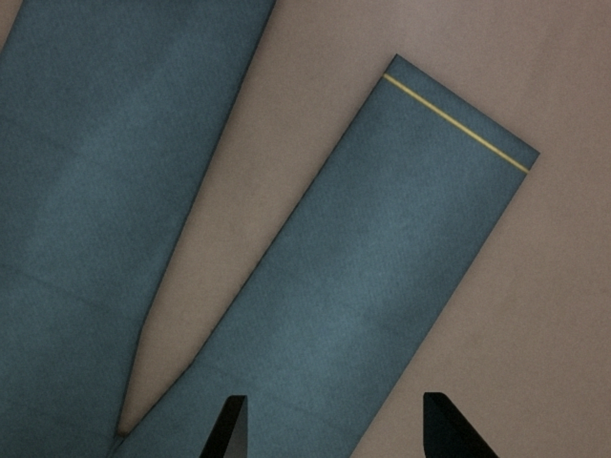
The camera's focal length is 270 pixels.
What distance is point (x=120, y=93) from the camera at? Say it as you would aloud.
one hundred sixty millimetres

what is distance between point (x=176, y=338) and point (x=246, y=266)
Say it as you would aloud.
sixty-nine millimetres

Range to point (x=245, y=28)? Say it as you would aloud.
one hundred sixty-two millimetres

